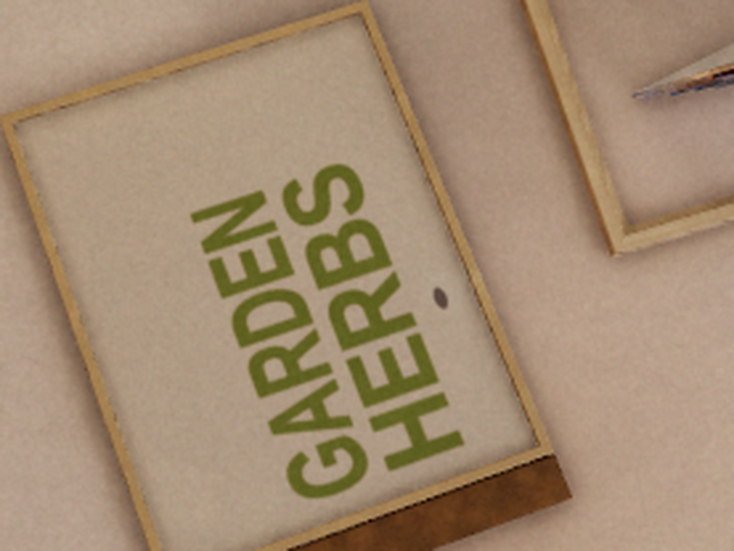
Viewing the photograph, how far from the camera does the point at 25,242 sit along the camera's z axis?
883mm

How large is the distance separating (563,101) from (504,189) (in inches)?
2.83

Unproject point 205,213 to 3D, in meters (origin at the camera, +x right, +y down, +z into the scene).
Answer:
(-0.108, -0.042, 0.882)

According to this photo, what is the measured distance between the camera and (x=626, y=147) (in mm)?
917

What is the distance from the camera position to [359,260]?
2.888 ft

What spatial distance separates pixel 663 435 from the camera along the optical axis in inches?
34.54

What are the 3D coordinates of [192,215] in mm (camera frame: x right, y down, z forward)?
(-116, -40, 881)

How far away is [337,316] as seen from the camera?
0.872m

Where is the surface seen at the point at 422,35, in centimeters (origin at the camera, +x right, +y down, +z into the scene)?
(3.9, -16.8, 92.7)

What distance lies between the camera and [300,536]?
836 mm

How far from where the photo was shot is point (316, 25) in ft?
2.976

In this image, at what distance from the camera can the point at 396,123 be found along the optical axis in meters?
0.901

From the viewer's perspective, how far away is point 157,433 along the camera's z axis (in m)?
0.851
